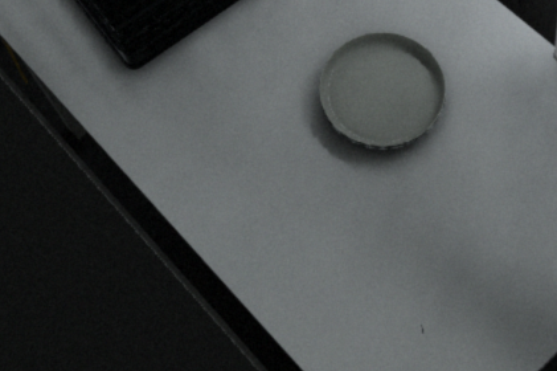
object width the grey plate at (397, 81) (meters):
0.2
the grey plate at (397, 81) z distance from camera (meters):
1.5
